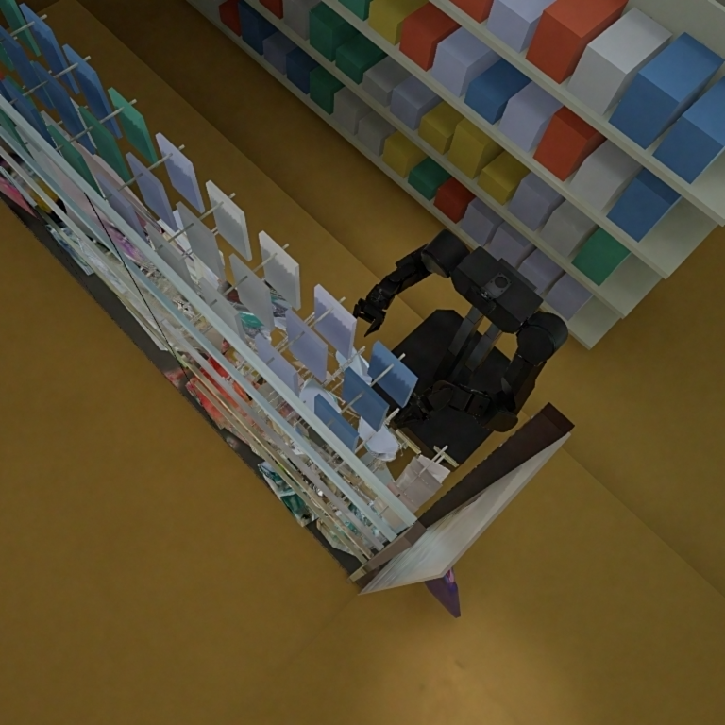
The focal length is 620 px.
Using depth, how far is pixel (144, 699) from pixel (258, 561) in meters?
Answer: around 0.71 m
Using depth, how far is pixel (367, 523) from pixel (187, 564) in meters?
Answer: around 0.87 m
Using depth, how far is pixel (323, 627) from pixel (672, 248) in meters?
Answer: around 2.19 m
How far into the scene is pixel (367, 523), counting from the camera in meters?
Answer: around 2.60 m
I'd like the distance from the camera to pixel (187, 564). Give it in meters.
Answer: around 2.81 m
